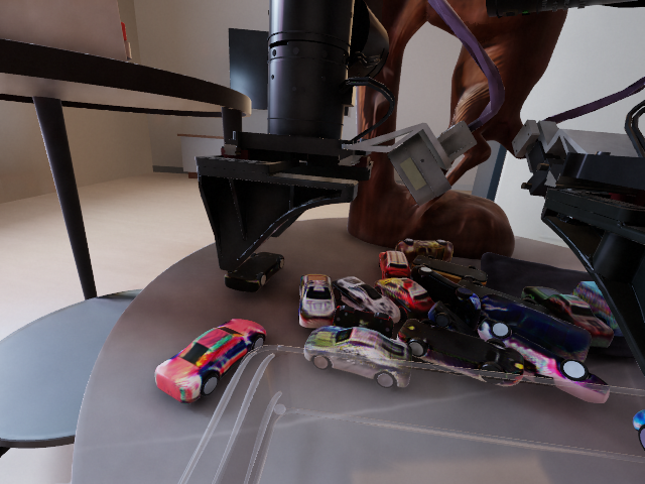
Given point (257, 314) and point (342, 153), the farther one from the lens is point (257, 314).
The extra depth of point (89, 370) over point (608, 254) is thirty-six centimetres.
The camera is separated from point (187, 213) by two hundred one centimetres.
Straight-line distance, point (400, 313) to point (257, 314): eleven centimetres.
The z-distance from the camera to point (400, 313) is twenty-three centimetres.
